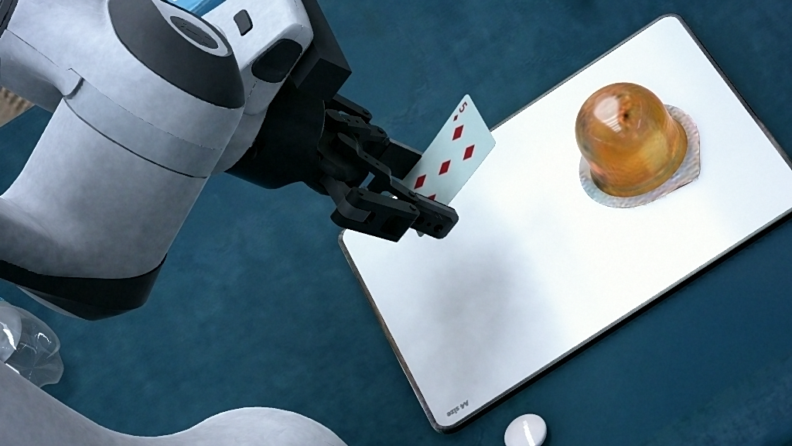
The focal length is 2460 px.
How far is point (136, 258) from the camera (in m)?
1.406
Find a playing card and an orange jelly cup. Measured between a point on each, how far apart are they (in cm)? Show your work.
Playing card: pixel (449, 159), depth: about 162.8 cm
Orange jelly cup: pixel (626, 118), depth: about 164.9 cm
Offset across the image: about 12.2 cm
Depth offset = 164.9 - 162.8 = 2.1 cm
Distance = sqrt(offset across the image^2 + depth offset^2) = sqrt(12.2^2 + 2.1^2) = 12.4 cm
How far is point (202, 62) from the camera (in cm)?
138.6
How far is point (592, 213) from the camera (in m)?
1.688
